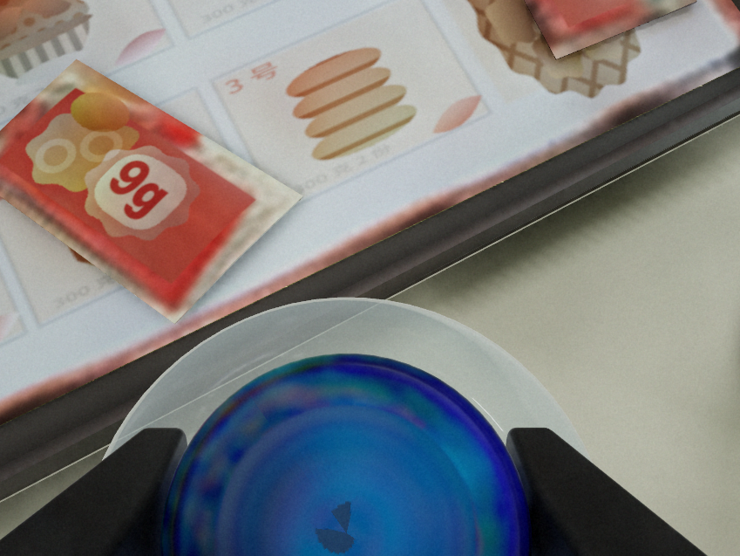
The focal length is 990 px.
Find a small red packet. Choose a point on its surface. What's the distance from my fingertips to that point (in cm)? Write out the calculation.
Where the fingertips would meet: at (326, 473), depth ~ 10.2 cm
Small red packet: at (142, 193), depth ~ 31.3 cm
Forward = object depth - fingertip depth = 31.3 - 10.2 = 21.1 cm
Right of the fingertips ~ -6.4 cm
Down from the fingertips ~ -4.7 cm
Distance = sqrt(forward**2 + right**2 + down**2) = sqrt(21.1**2 + (-6.4)**2 + (-4.7)**2) = 22.5 cm
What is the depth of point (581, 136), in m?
0.331
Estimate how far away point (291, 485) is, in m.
0.083
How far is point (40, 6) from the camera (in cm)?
34.2
